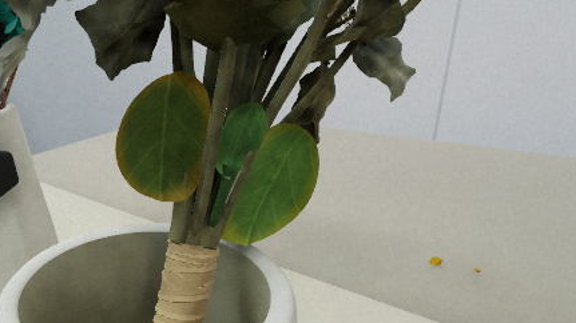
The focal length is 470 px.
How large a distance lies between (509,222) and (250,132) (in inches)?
15.71

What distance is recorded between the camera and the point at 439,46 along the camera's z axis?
27.71 inches

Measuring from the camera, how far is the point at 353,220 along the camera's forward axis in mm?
428

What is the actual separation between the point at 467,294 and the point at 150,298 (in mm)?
264

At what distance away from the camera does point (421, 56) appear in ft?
2.349

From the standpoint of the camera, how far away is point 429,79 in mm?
719

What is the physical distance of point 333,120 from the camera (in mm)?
795

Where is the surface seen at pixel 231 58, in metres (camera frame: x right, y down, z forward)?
(-0.010, -0.017, 0.080)

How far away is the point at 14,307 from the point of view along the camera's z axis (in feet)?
0.235

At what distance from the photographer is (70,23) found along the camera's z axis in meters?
1.046

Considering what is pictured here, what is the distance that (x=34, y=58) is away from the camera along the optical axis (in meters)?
1.157

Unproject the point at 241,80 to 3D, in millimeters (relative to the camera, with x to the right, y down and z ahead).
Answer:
(-10, -15, 90)

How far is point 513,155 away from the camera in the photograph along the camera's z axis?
0.619 m

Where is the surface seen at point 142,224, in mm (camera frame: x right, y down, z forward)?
(-35, 15, 107)

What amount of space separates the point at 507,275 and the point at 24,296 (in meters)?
0.340
